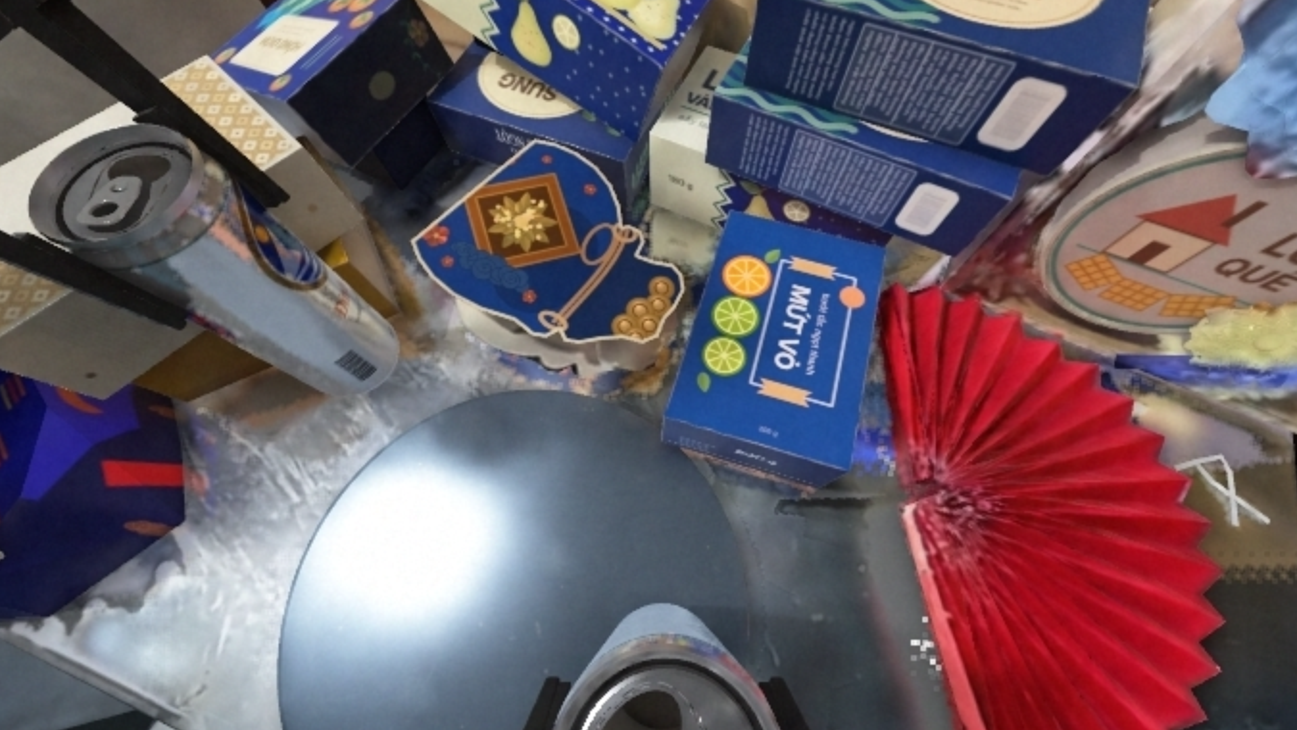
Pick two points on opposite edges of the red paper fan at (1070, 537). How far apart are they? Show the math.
Real span ≈ 15.7 cm
Edge pixels: (920, 581), (1183, 505)
Apparent span = √((1183 - 920)² + (581 - 505)²) = 274 px
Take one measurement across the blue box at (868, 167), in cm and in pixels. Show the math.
Real span ≈ 15.3 cm
Edge pixels: (713, 92), (987, 226)
Apparent span = √((987 - 713)² + (226 - 92)²) = 305 px
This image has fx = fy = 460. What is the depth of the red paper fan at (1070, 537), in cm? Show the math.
Distance = focal length × real span / apparent span = 460 × 15.7 / 274 = 26.4 cm
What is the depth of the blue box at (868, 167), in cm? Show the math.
Distance = focal length × real span / apparent span = 460 × 15.3 / 305 = 23.1 cm
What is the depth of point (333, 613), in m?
0.25
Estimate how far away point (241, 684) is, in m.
0.24
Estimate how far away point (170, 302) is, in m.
0.17
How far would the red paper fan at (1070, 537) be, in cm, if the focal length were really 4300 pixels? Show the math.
Distance = focal length × real span / apparent span = 4300 × 15.7 / 274 = 246.4 cm
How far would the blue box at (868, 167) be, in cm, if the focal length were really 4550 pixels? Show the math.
Distance = focal length × real span / apparent span = 4550 × 15.3 / 305 = 228.2 cm
